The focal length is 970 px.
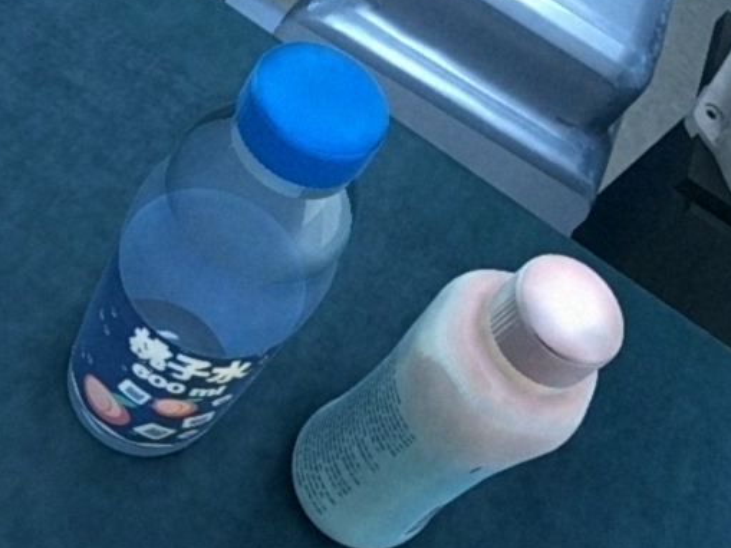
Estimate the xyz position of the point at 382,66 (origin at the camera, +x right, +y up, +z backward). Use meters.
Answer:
(0.012, 0.142, -0.664)

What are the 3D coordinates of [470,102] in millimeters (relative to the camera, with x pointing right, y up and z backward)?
(72, 119, -670)

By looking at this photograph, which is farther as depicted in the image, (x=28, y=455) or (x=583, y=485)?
(x=583, y=485)

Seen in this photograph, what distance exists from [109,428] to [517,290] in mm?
174

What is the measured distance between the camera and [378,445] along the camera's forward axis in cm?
36.2

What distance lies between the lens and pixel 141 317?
1.030 feet

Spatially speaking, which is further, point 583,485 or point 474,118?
point 474,118

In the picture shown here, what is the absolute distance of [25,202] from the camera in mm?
437

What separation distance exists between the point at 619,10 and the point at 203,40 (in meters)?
0.30

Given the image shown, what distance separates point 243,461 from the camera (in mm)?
422

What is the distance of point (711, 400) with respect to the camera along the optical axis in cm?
56.0

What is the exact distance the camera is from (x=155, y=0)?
1.740 feet

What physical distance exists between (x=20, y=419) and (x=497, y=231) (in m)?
0.28

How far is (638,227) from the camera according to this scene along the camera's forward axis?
70.6cm

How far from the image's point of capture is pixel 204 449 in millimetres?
417

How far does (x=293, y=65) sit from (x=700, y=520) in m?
0.37

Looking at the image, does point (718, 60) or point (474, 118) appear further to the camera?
point (718, 60)

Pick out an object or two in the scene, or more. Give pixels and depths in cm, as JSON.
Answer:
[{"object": "clear drink bottle", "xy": [224, 253], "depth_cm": 27.4}]
